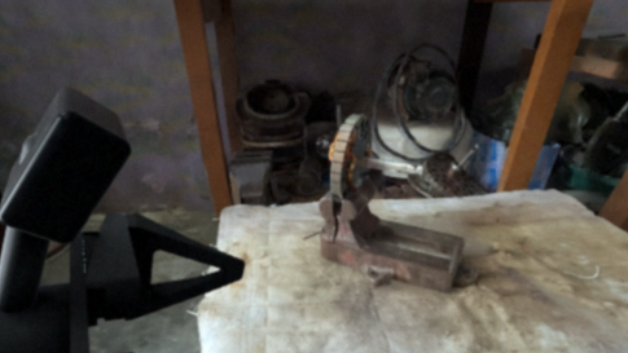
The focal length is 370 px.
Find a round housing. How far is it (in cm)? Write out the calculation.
Position in the image: (289, 110)
Opposite edges: (234, 103), (309, 103)
Span in the image = 309 - 234 = 75 px
Physical span: about 24.0 cm
Depth = focal length * physical span / span in the image = 370 * 24.0 / 75 = 118.4 cm
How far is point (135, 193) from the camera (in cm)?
154.4
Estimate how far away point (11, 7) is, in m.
1.207
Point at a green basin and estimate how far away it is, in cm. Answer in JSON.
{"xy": [578, 175], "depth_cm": 113.4}
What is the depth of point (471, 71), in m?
1.208
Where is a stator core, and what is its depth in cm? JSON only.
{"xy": [342, 175], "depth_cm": 58.0}
